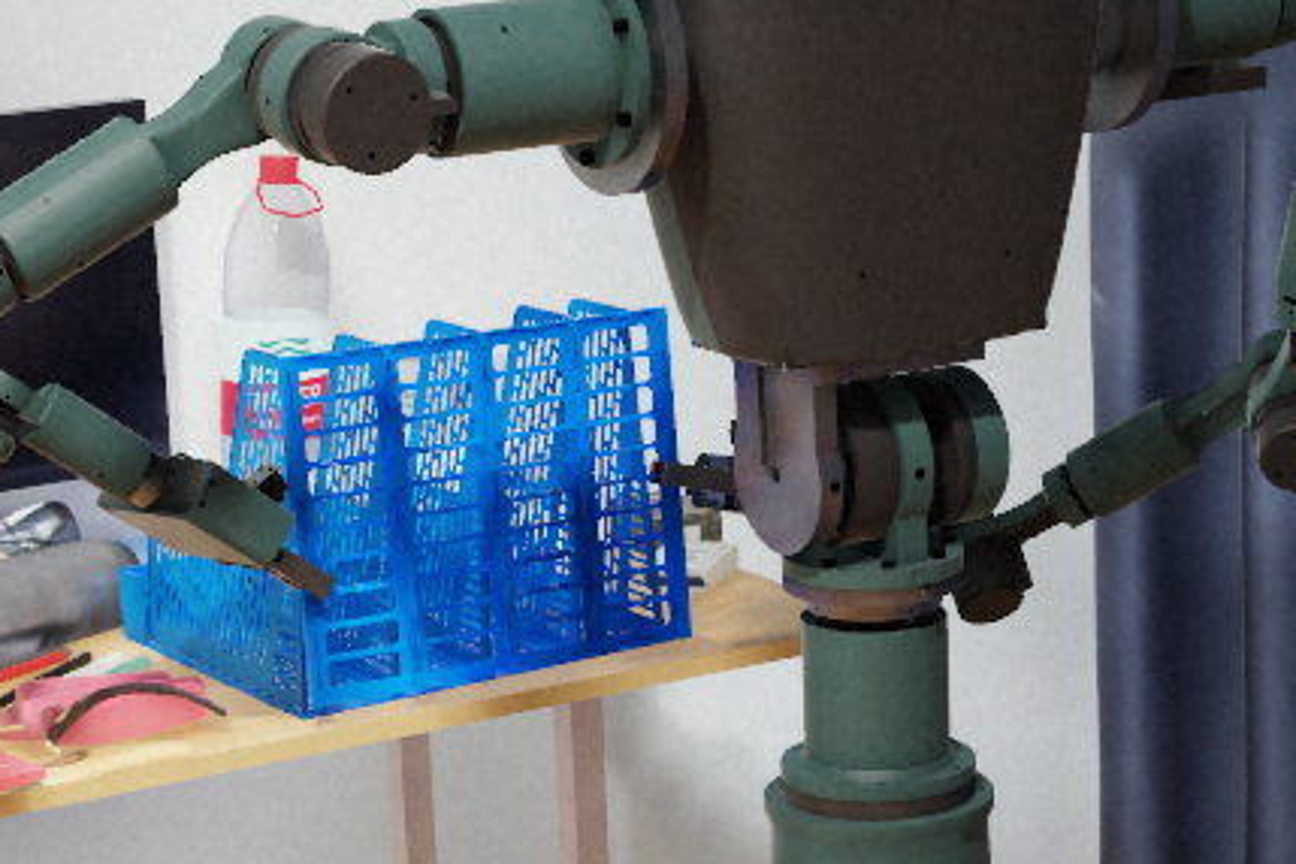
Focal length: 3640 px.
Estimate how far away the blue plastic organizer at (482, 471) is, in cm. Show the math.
Actual size ≈ 25.5 cm
Opposite edges: (464, 332), (510, 673)
Size in pixels = √((510 - 464)² + (673 - 332)²) = 344 px
Distance from the camera = focal length · actual size / size in pixels = 3640 · 25.5 / 344 = 269.8 cm
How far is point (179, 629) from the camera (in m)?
2.831
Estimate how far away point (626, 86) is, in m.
2.260
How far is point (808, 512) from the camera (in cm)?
240.4
